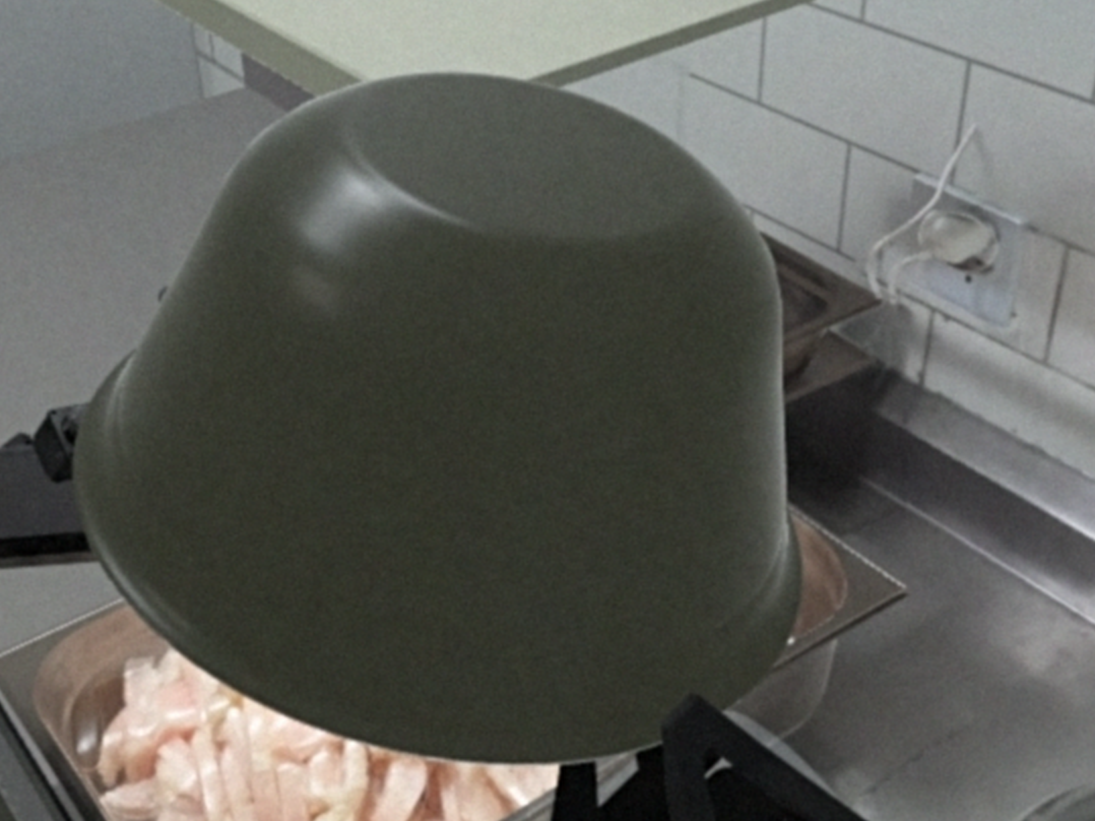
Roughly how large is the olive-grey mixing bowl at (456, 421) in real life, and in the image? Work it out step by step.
True size ≈ 24.1 cm
Opposite edges: (83, 418), (783, 418)
Apparent size = 783 − 83 = 700 px
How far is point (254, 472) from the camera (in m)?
0.436
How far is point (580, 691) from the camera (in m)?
0.441
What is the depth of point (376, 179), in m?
0.437
